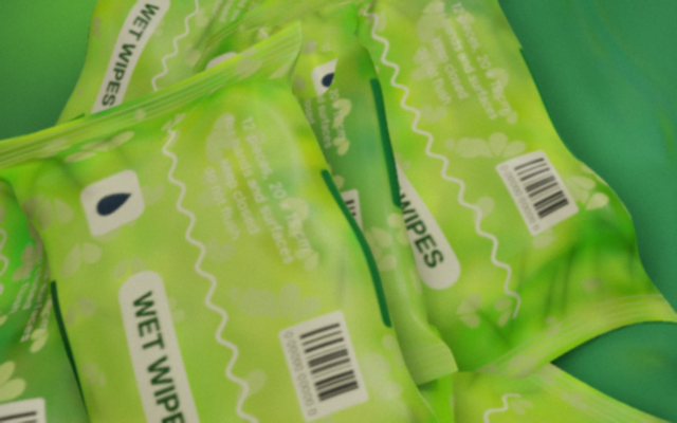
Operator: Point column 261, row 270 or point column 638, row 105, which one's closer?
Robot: point column 261, row 270
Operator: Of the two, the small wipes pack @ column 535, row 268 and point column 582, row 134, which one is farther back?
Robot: point column 582, row 134
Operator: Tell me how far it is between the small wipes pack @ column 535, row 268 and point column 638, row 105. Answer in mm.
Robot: 74
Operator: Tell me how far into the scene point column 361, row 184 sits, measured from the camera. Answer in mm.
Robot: 230
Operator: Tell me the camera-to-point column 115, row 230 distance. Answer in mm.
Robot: 210
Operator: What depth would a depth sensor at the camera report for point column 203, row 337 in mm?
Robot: 199
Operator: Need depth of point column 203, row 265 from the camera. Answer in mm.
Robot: 204
